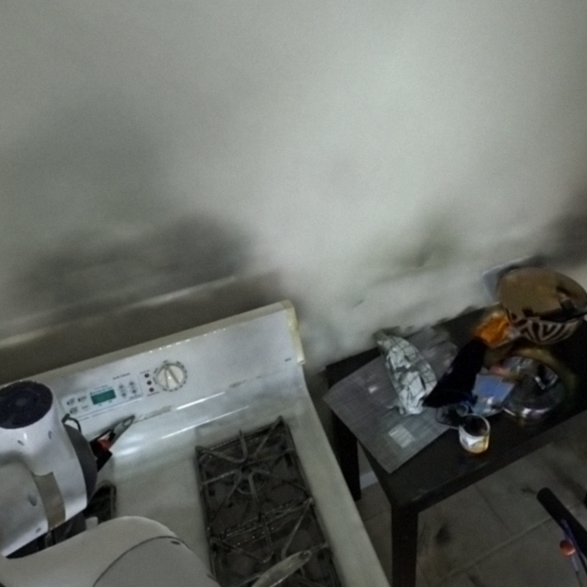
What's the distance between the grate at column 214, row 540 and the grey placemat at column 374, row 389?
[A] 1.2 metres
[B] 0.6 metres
[B]

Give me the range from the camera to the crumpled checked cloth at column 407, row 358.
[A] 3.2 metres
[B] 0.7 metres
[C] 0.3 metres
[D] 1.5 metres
[D]

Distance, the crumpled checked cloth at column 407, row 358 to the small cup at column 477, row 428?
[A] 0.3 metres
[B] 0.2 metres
[A]

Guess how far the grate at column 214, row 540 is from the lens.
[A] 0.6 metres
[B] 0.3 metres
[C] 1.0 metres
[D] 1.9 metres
[C]

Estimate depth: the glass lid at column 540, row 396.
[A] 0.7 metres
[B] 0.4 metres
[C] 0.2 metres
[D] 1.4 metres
[D]

